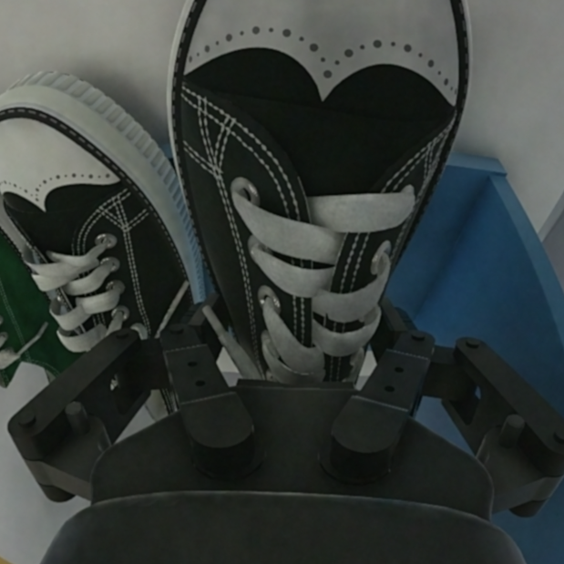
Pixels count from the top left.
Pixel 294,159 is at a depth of 74 millimeters.
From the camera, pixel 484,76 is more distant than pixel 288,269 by 29 millimeters.
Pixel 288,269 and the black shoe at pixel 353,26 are 56 millimeters apart.
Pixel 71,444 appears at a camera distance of 67 millimeters.
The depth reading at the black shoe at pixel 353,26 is 53 millimeters.
